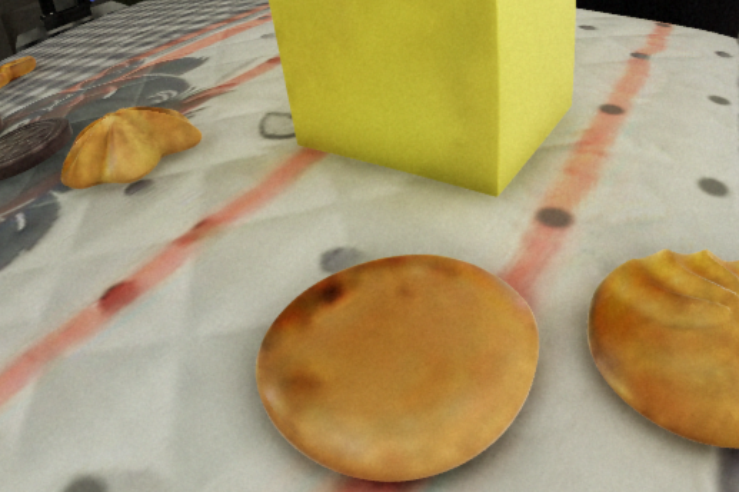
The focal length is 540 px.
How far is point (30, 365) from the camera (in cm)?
9.2
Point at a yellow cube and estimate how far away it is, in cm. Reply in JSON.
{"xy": [466, 23], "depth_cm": 9.3}
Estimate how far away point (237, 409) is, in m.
0.078
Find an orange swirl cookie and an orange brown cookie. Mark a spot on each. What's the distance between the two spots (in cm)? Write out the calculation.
Orange swirl cookie: at (725, 355), depth: about 5.6 cm
Orange brown cookie: at (343, 398), depth: about 7.0 cm
Difference in the image plane: about 5.2 cm
Depth difference = 7.0 - 5.6 = 1.4 cm
Distance = sqrt(difference in the image plane^2 + depth difference^2) = sqrt(5.2^2 + 1.4^2) = 5.4 cm
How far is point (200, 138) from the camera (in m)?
0.158
